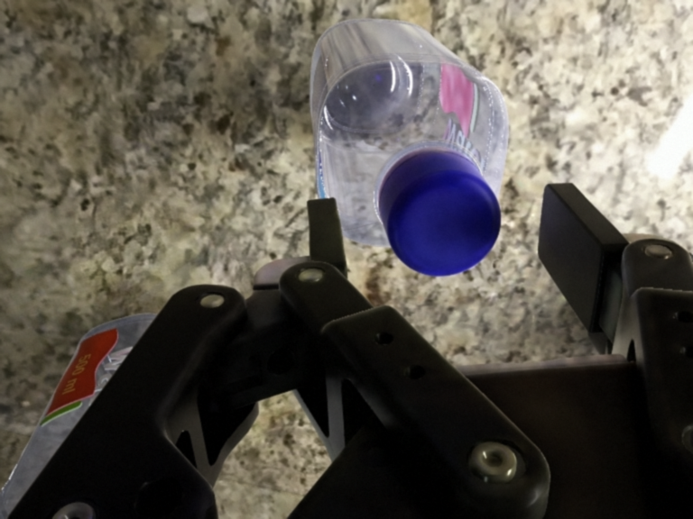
> does the camera sit more than 10 inches from the spot at pixel (45, 357)
Yep
> what is distance between the spot at pixel (151, 496) and the spot at pixel (522, 146)
I need it in inches.
12.2
> What's the distance from my viewpoint to the spot at pixel (124, 268) in inches?
14.4
> Has the spot at pixel (522, 146) got more than 8 inches of space between it and the camera?
Yep
> how far apart the spot at pixel (611, 450) and the spot at pixel (45, 357)
I need it in inches.
14.7
> What's the camera depth reading for the spot at pixel (151, 496) in inches?
3.1
> Is the spot at pixel (23, 228) in front of the spot at pixel (383, 388), as seen from the camera?
Nope
